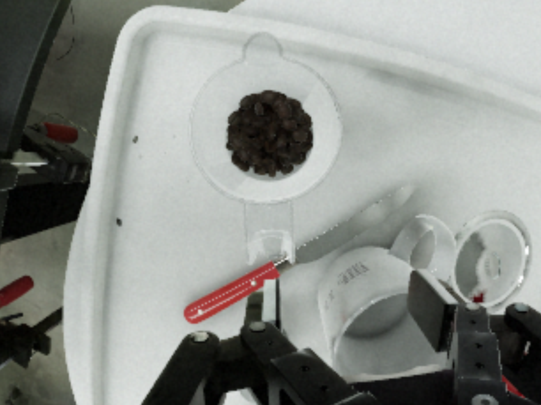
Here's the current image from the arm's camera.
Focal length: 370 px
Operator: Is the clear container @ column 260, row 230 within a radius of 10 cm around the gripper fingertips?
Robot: Yes.
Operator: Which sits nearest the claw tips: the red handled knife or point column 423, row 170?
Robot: The red handled knife.
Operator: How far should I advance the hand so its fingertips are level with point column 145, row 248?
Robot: 12 cm.
